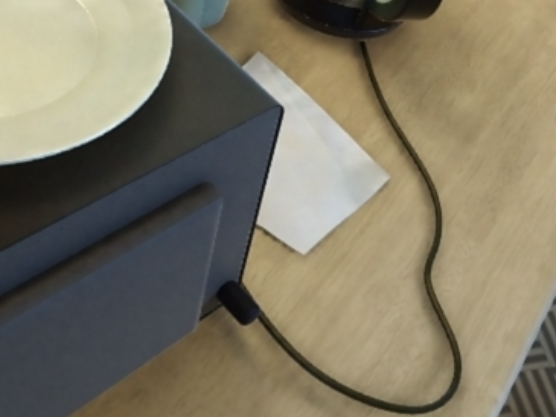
Depth reading at point 483,75 in centimeters?
81.8 centimetres
Depth reading at the black power cord at 454,344 in centimeters?
63.0 centimetres
Depth reading at point 49,145 in centimeters?
40.0 centimetres
